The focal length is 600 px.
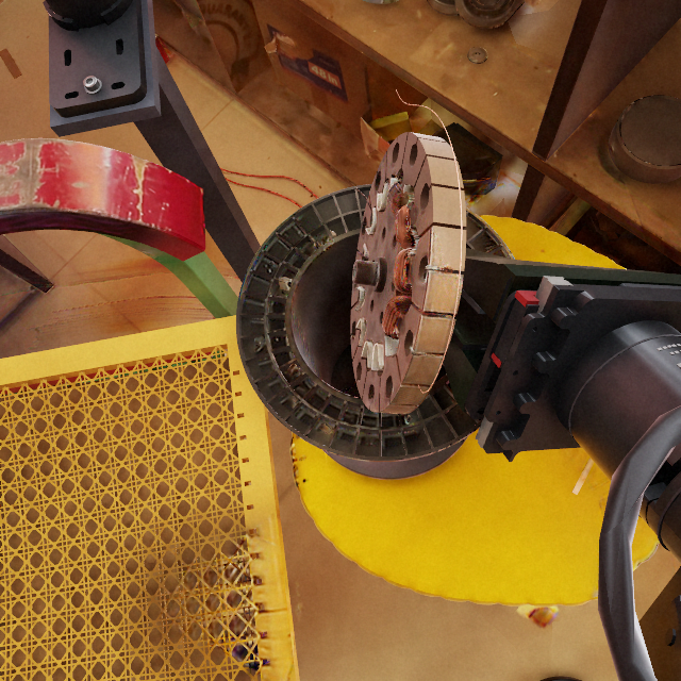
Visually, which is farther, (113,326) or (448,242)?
(113,326)

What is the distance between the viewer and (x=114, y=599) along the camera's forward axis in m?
0.492

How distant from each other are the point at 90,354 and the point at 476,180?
2.136 feet

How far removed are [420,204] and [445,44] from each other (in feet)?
1.641

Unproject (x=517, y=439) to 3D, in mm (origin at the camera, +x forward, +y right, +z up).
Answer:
(244, 73, -41)

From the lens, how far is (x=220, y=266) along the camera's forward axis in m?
1.076

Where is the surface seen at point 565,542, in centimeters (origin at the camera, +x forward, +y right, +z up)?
(46.1, 17.4, -15.6)

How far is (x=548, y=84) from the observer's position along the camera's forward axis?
2.031 ft

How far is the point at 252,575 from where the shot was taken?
44.7 cm

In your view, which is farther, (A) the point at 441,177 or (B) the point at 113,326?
(B) the point at 113,326

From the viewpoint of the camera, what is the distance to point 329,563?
35.76 inches

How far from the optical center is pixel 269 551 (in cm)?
45.0

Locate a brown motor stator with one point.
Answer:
(424, 260)

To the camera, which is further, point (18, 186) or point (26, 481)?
point (26, 481)

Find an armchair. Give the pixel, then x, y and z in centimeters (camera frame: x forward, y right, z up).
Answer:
[54, 192], at (33.2, -15.9, 8.3)

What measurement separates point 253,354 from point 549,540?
28.9 cm

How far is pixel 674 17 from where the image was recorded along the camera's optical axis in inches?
23.64

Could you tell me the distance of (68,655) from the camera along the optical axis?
483mm

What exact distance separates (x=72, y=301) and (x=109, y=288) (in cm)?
7.0
